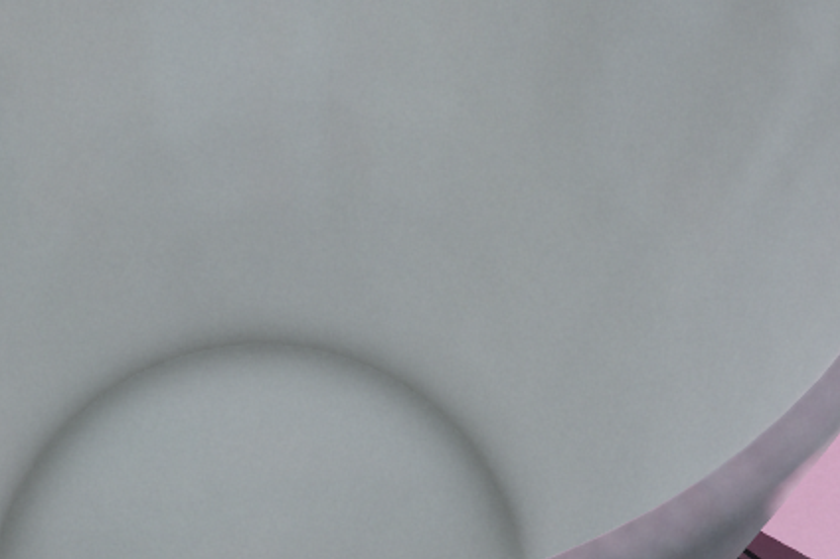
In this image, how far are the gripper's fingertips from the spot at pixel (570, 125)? Roughly 0.052 metres.
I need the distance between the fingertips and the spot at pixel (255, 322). Roughly 0.032 metres.
